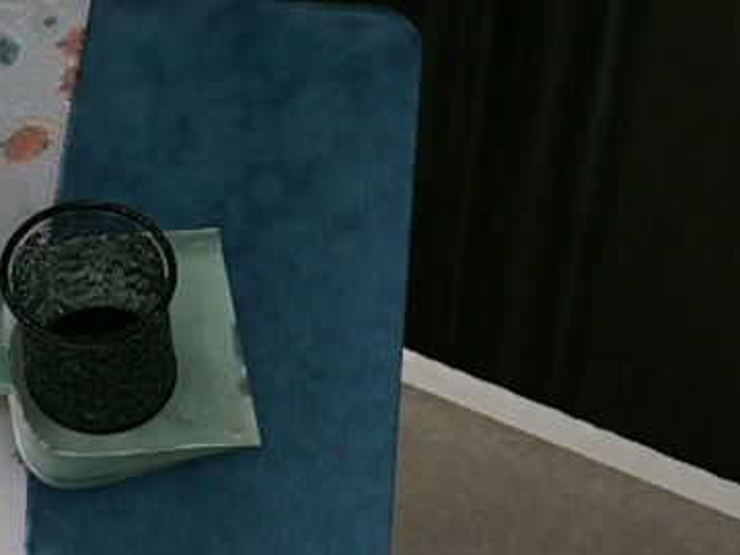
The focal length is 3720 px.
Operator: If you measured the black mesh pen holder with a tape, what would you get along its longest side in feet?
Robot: 0.4
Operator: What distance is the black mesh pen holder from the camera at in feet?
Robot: 6.5
